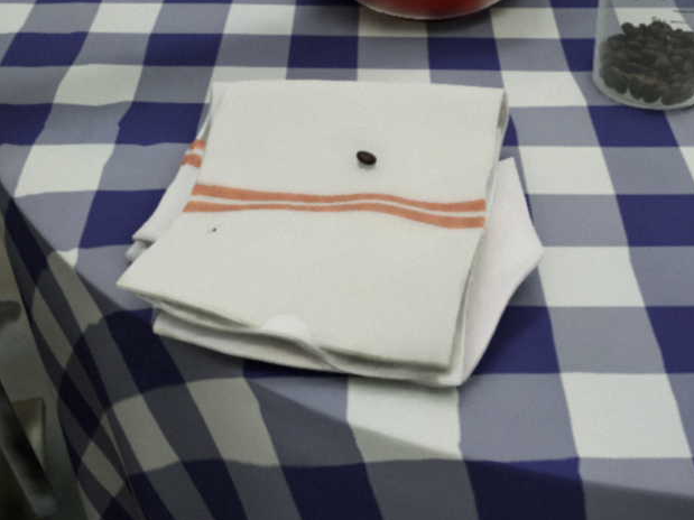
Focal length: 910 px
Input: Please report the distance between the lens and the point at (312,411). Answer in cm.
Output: 36.0
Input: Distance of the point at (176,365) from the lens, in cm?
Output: 40.1
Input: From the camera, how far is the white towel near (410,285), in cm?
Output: 36.6
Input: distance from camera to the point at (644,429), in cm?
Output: 34.7
